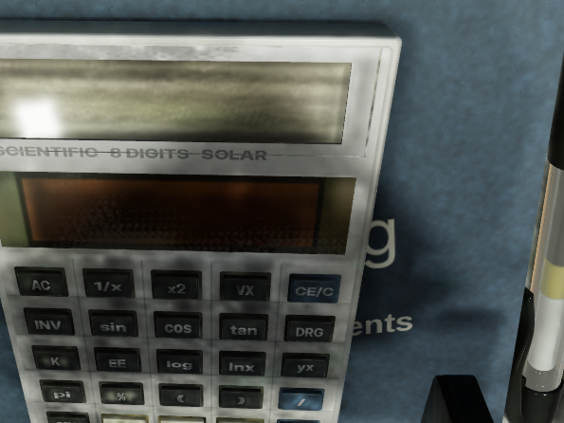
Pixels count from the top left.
Give me the depth of the grey calculator at <241, 258>. I need it in mm.
Answer:
125
What distance is point <30, 37> from the camera at (mm)?
Answer:
100
I want the depth gap: how far behind point <391, 136> is point <118, 409> (mm)?
Answer:
23
What's the distance from my viewpoint to point <300, 244> (mm)?
Answer:
124
